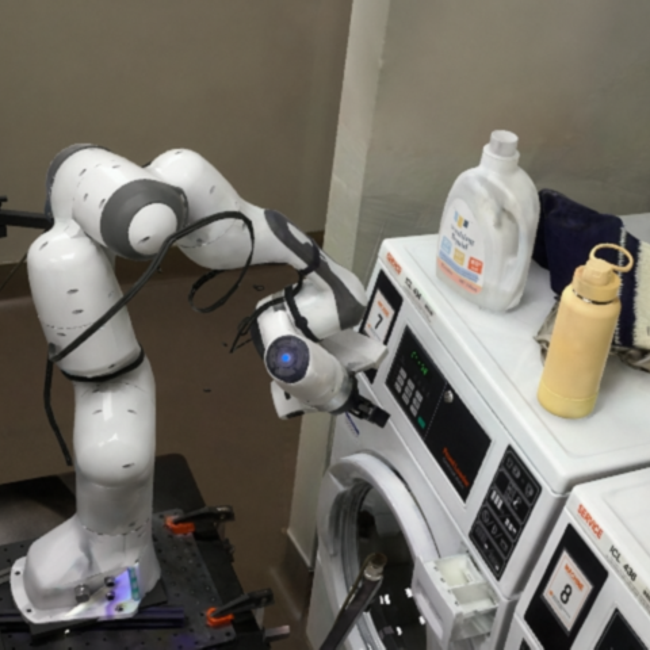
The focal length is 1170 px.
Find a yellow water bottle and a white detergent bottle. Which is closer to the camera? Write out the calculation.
Yellow water bottle: at (574, 332), depth ~ 174.5 cm
White detergent bottle: at (481, 202), depth ~ 196.2 cm
Compare the depths: 174.5 < 196.2
Closer: yellow water bottle
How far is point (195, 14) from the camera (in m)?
3.46
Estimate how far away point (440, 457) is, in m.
1.99
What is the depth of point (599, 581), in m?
1.65
